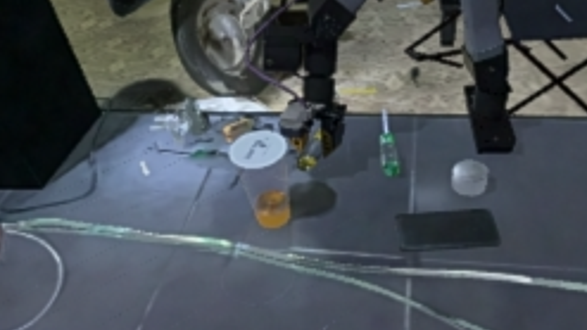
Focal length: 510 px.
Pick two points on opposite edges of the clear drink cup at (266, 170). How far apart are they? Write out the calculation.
Actual size ~ 15.5 cm
Endpoints: (250, 133), (288, 218)
Apparent size = sqrt((288 - 250)**2 + (218 - 133)**2) = 93 px
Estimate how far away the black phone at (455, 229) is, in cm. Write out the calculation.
Actual size ~ 15.7 cm
Endpoints: (396, 233), (496, 227)
Apparent size = sqrt((496 - 396)**2 + (233 - 227)**2) = 100 px
Distance = focal length * actual size / apparent size = 510 * 15.7 / 100 = 80.1 cm
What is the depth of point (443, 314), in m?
0.707
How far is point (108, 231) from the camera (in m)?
0.876
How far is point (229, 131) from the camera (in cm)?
102.3
